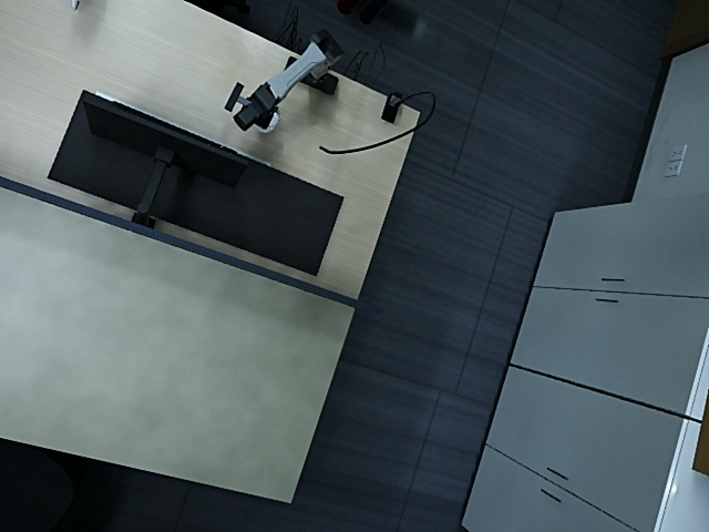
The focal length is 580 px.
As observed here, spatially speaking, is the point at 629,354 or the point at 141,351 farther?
the point at 629,354

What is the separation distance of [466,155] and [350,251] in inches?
50.59

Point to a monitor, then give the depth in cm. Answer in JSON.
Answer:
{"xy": [151, 133], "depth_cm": 173.9}

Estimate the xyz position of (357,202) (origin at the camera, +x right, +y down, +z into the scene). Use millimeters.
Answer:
(11, -243, 2207)

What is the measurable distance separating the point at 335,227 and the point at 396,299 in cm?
97.4

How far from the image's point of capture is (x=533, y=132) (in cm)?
330.2

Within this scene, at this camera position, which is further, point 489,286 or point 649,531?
point 489,286

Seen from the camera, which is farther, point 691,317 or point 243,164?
point 691,317

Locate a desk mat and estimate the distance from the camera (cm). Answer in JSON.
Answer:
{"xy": [295, 228], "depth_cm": 212.9}

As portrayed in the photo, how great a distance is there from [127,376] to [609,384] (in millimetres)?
1951

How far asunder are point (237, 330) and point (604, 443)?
158.7 cm

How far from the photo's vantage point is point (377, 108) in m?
2.230

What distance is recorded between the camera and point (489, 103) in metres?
3.214

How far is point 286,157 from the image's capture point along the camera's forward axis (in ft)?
6.966

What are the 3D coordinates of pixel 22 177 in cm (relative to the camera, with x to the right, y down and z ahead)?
(-107.1, -28.4, 186.3)

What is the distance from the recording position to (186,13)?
2.015 meters

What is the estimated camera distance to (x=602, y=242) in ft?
9.333

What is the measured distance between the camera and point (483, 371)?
3.212 meters

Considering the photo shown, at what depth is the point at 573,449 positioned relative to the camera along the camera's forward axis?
8.405 feet
